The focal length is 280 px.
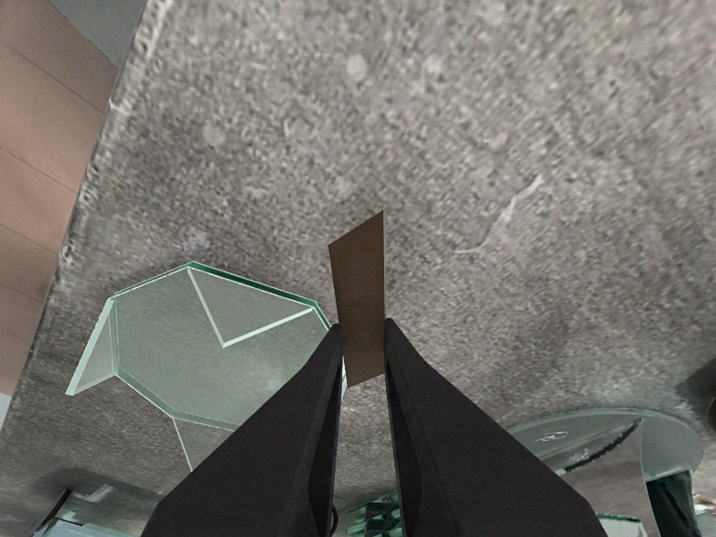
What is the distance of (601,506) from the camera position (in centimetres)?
18.9

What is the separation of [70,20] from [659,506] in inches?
40.17

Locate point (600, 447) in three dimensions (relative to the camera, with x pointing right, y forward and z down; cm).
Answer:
(17.9, 20.6, 13.3)

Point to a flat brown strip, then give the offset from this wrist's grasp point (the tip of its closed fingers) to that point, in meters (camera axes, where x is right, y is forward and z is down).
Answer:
(353, 286), offset (-0.003, -0.016, -0.020)

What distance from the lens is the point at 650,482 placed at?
248mm

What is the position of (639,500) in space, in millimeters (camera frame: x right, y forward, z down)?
(180, 179, 148)

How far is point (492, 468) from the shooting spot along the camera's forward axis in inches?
1.66

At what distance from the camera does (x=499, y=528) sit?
3.4 cm

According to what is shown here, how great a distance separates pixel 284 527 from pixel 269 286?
0.12 meters

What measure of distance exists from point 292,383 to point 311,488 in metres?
0.04

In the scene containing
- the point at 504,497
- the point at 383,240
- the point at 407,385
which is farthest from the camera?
the point at 383,240

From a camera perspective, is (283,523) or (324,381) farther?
(324,381)

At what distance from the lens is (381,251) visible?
8.9cm

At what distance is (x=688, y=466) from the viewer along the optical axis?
23.0 centimetres

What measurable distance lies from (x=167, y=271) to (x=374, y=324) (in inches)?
4.47

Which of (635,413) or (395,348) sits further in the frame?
(635,413)

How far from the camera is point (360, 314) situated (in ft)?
0.34

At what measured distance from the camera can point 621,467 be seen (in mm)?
193
